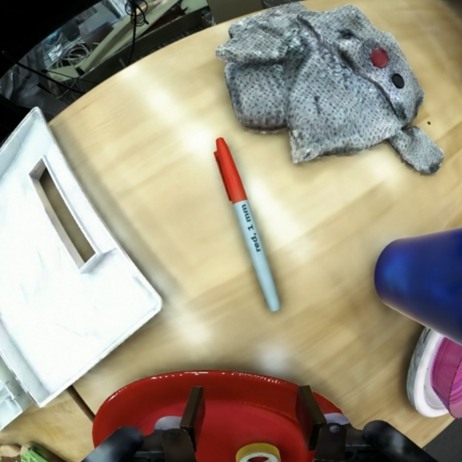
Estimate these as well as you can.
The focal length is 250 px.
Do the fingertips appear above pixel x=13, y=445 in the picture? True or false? true
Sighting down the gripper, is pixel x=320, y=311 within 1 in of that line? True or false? false
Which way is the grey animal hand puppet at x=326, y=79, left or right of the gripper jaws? right
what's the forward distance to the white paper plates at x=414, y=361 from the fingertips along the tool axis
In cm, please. 4.9 cm
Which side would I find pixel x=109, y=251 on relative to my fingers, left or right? left
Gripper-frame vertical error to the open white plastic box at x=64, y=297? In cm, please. 3.6 cm up
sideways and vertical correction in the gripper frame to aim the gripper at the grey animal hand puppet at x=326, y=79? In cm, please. 6.6 cm to the right, 22.5 cm up
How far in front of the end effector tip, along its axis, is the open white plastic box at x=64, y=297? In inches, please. 2.3 in
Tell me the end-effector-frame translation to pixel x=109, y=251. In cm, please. 10.7 cm to the left, 8.3 cm up, 4.6 cm forward
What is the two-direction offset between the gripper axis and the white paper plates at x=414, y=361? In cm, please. 15.7 cm to the right, 2.6 cm down
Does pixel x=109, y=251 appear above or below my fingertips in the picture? above
